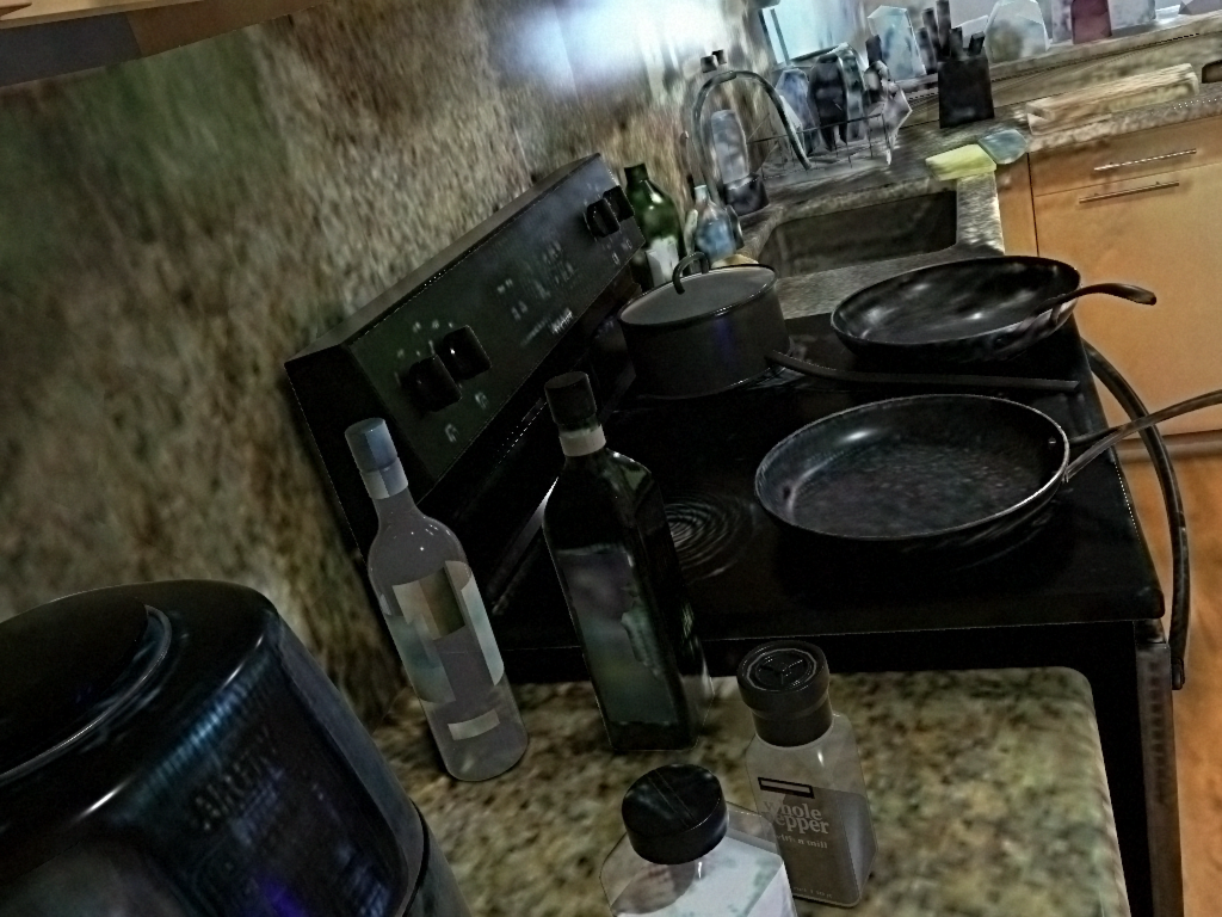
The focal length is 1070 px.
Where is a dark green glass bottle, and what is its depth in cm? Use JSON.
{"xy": [633, 578], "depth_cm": 77.4}
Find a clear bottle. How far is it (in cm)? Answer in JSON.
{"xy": [421, 582], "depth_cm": 79.0}
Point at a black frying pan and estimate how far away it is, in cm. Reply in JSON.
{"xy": [938, 472], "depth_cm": 101.2}
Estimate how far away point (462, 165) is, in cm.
128.1
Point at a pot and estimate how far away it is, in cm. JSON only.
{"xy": [668, 351], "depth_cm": 132.9}
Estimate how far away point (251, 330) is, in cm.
88.6
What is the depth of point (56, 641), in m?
0.493
